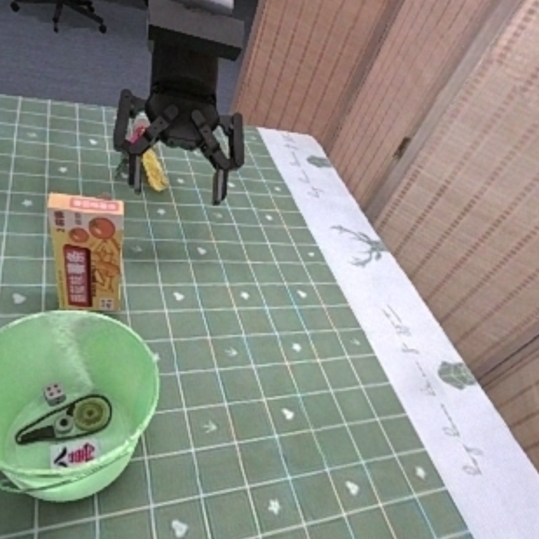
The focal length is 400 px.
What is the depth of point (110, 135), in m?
0.772
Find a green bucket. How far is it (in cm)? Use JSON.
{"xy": [115, 367], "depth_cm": 40.5}
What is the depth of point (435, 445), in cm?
51.3
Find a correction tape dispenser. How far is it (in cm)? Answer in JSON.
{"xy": [51, 424], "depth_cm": 38.8}
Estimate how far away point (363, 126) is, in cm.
108.9
